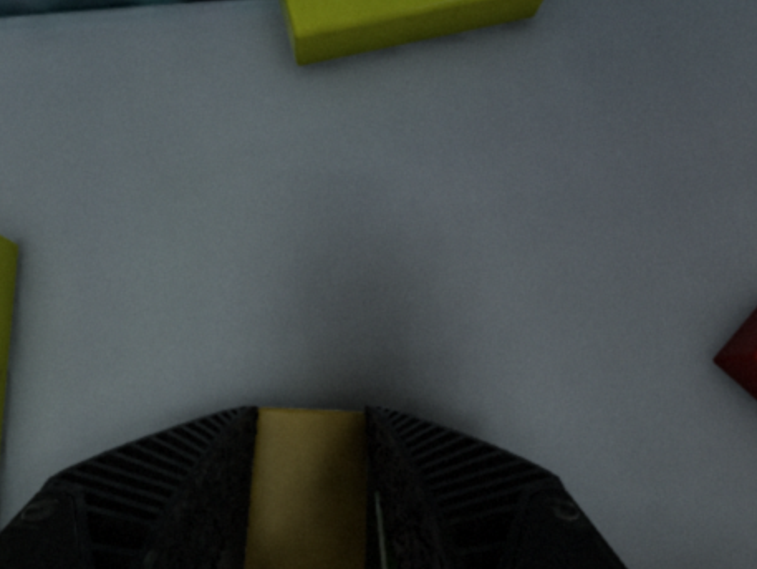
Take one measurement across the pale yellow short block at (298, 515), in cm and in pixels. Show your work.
Real size ≈ 2.9 cm
Endpoints: (248, 514), (365, 517)
Apparent size = √((365 − 248)² + (517 − 514)²) = 117 px
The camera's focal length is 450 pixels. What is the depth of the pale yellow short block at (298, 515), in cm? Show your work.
Depth = focal length × real size ÷ apparent size = 450 × 2.9 ÷ 117 = 11.2 cm
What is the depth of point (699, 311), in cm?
14.3
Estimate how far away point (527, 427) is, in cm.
13.3
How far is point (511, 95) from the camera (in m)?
0.162
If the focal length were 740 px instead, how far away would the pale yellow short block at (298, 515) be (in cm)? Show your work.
Depth = focal length × real size ÷ apparent size = 740 × 2.9 ÷ 117 = 18.3 cm
